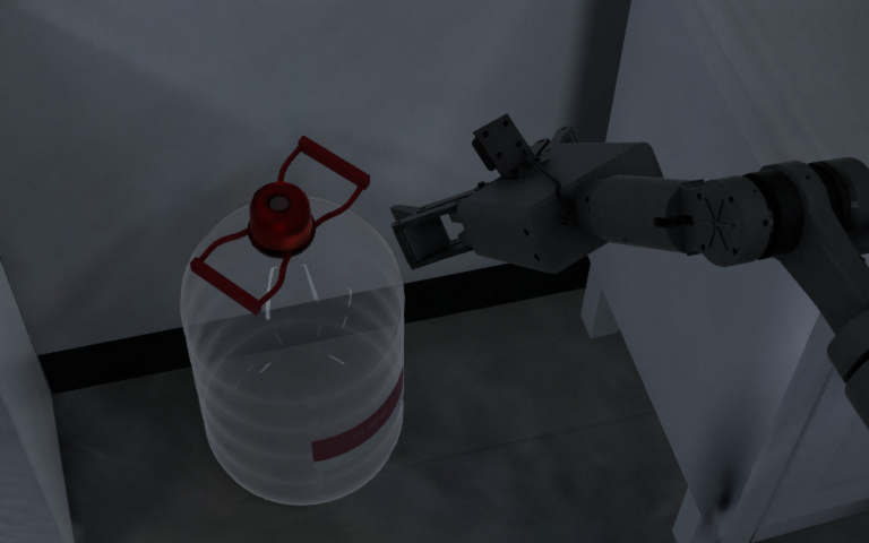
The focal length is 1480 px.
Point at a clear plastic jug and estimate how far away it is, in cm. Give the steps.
Location: (319, 422)
Opposite edges: (186, 346), (404, 299)
Span in pixels = sqrt((404 - 186)^2 + (346 - 299)^2) = 223 px
Physical span: about 26.4 cm
Distance from the camera = focal length * physical span / span in pixels = 1480 * 26.4 / 223 = 175.2 cm
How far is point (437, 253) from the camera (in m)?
0.98
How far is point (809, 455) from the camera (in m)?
1.63
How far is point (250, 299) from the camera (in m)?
1.61
